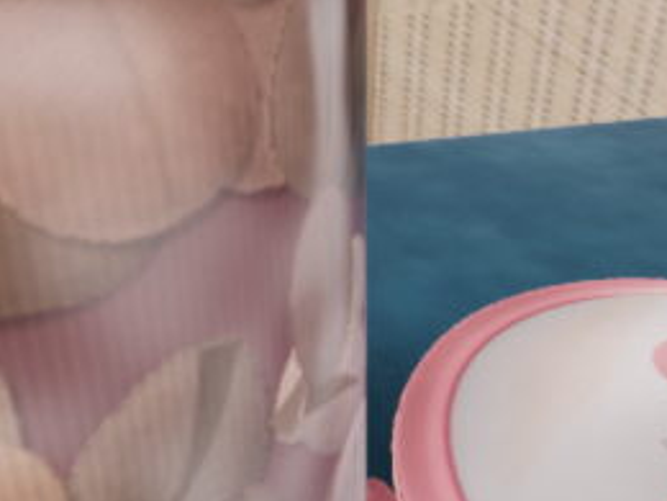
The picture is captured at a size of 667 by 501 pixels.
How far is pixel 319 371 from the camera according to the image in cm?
5.3

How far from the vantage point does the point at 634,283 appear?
96 millimetres

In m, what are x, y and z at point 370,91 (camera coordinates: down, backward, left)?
(-0.204, -0.946, -0.058)

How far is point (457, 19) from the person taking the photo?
92.5 cm

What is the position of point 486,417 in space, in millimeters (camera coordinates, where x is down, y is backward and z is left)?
(17, -69, -16)

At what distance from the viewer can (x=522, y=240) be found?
21.8cm

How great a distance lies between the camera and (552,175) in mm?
274

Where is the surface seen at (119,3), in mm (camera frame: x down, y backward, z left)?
(-11, -33, 9)

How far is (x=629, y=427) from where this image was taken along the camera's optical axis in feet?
0.22

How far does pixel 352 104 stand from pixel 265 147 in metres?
0.01

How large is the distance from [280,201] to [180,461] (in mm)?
17

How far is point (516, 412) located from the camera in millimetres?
70

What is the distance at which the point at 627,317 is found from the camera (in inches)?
3.45

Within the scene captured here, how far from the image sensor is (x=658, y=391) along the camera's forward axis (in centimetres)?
7.3
